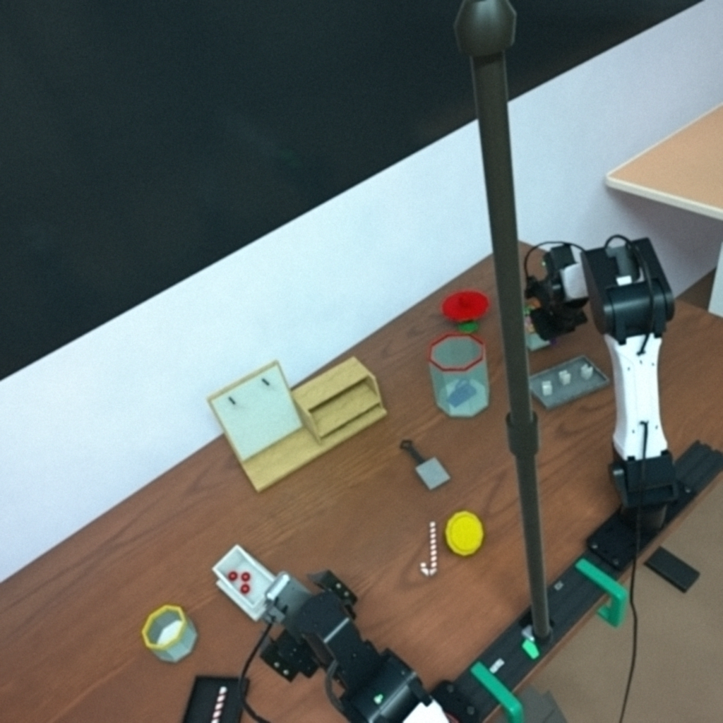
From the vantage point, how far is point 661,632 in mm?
1569

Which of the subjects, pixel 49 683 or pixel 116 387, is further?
pixel 116 387

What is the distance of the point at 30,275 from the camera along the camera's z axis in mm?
1006

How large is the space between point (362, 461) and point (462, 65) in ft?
2.944

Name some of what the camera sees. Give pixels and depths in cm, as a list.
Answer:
- yellow lid (464, 531): 102.8 cm
- rack (296, 434): 131.4 cm
- tall jar (469, 378): 119.2 cm
- red lid (461, 305): 143.3 cm
- scoop (426, 472): 115.4 cm
- grey tray (565, 381): 126.1 cm

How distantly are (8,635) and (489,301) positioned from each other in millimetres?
1235

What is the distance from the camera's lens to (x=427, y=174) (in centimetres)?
143.4

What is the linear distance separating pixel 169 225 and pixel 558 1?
3.483 feet

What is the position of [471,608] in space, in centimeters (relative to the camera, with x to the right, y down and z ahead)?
(17.5, 39.1, 96.6)

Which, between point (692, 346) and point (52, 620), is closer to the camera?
point (52, 620)

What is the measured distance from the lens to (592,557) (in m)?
0.967

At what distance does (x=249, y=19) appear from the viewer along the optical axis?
3.408 feet

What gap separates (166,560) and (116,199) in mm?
666

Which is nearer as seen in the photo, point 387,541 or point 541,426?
point 387,541

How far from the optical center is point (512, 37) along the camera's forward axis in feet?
1.171

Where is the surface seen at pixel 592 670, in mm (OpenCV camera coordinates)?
(584, 780, 1537)

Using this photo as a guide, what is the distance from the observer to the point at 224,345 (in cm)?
129.9

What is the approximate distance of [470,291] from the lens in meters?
1.464
